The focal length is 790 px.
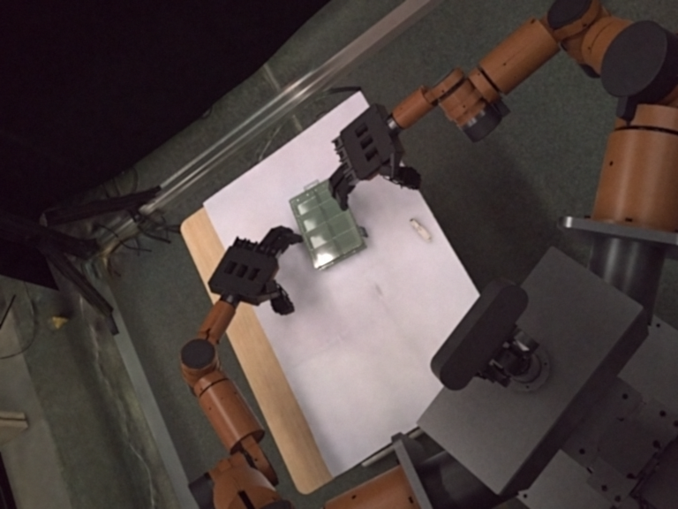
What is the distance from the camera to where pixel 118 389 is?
282.7cm

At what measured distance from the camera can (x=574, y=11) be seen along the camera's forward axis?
1.464 metres

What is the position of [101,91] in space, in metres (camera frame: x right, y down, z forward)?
(-0.758, -0.519, 2.514)

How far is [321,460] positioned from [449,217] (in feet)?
3.236

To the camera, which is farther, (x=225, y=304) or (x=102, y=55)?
(x=102, y=55)

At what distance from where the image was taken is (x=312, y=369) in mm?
1864

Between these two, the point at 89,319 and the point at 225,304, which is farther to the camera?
the point at 89,319

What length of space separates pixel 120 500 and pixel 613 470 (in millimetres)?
2115

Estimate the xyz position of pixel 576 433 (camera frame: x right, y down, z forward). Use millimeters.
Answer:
(404, 305, 1344)

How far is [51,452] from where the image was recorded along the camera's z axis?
287.4 centimetres

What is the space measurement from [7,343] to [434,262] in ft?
6.530

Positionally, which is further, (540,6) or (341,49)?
(341,49)

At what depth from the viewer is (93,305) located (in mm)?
2783

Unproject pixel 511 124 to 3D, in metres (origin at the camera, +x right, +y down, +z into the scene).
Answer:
(0.548, -0.414, 2.505)

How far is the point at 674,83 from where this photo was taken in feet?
3.892

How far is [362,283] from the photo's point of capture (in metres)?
1.868

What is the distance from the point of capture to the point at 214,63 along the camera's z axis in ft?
8.694

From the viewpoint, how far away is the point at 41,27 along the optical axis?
219.5 centimetres

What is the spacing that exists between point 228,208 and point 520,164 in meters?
0.961

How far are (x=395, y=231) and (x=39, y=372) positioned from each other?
1.754m

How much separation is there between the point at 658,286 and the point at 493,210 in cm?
126.7

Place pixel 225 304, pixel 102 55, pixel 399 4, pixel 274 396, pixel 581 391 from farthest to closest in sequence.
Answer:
1. pixel 399 4
2. pixel 102 55
3. pixel 274 396
4. pixel 225 304
5. pixel 581 391

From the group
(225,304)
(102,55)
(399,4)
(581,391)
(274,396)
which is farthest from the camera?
(399,4)
